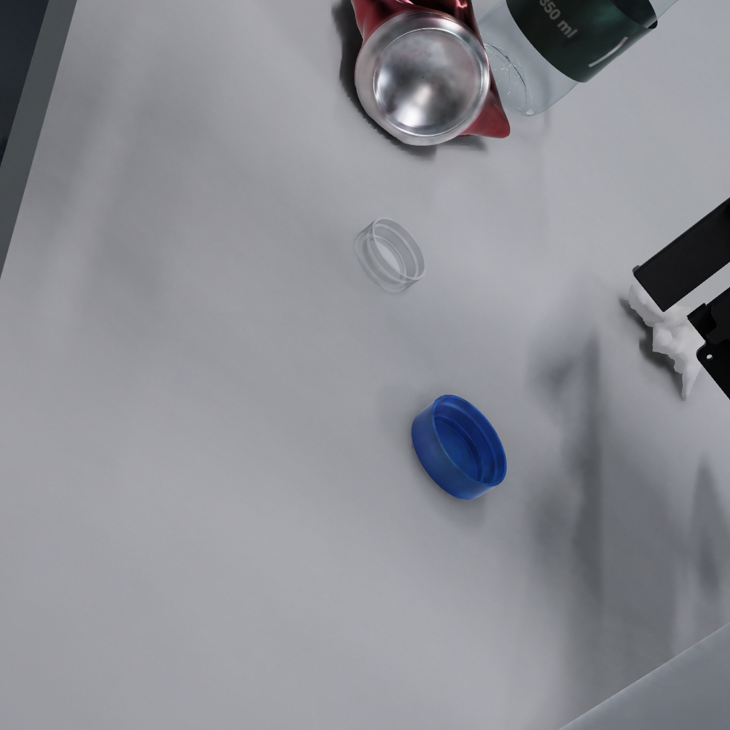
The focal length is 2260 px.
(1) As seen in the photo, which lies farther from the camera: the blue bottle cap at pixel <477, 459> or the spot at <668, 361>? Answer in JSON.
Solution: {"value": "spot at <668, 361>"}
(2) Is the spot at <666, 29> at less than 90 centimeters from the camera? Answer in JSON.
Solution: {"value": false}
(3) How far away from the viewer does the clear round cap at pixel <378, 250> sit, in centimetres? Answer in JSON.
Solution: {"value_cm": 90.8}
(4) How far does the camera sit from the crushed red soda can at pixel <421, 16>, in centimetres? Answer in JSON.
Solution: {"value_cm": 96.8}
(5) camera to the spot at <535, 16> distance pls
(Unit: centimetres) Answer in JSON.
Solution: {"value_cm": 104.4}
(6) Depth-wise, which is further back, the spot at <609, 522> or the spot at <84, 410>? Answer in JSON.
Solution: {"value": "spot at <609, 522>"}
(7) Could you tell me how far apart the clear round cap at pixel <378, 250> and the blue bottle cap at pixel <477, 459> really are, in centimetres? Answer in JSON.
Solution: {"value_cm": 9.3}
